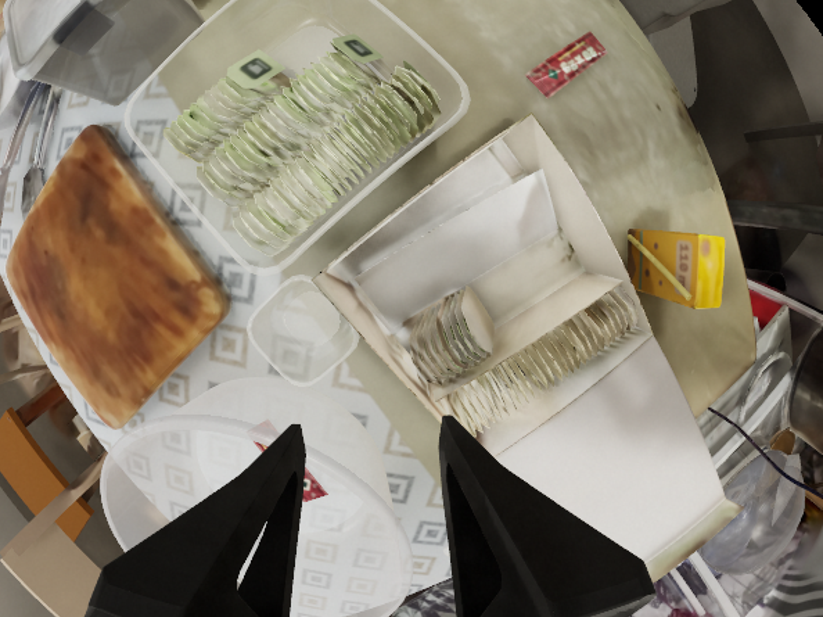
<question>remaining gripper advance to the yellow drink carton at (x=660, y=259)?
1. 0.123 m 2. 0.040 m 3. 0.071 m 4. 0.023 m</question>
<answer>1. 0.123 m</answer>
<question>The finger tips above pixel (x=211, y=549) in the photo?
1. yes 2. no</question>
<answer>1. yes</answer>
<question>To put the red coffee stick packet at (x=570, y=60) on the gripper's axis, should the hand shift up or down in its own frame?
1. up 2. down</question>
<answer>1. up</answer>
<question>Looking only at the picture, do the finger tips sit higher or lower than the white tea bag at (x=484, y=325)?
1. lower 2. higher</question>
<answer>1. lower</answer>
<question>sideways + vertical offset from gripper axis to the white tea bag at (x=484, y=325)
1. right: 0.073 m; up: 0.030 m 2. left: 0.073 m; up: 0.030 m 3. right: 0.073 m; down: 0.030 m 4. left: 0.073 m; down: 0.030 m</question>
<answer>3. right: 0.073 m; down: 0.030 m</answer>
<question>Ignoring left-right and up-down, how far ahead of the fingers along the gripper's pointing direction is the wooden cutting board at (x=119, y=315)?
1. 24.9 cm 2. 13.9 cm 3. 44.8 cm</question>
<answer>2. 13.9 cm</answer>
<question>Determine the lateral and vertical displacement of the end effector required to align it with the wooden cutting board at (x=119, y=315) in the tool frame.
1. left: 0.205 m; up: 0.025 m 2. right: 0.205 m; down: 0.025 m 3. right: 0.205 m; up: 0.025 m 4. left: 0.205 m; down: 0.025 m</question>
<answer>4. left: 0.205 m; down: 0.025 m</answer>
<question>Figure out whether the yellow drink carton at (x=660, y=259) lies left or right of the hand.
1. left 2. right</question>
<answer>2. right</answer>
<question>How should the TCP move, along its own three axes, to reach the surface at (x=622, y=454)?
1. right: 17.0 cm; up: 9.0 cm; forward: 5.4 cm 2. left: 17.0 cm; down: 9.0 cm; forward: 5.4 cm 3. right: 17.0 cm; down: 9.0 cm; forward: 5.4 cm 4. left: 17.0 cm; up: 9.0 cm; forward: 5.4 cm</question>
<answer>3. right: 17.0 cm; down: 9.0 cm; forward: 5.4 cm</answer>
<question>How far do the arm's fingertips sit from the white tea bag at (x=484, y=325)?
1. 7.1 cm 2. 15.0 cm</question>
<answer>2. 15.0 cm</answer>
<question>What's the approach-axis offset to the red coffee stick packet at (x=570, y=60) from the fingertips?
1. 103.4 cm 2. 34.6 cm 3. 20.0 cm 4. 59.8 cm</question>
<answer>3. 20.0 cm</answer>
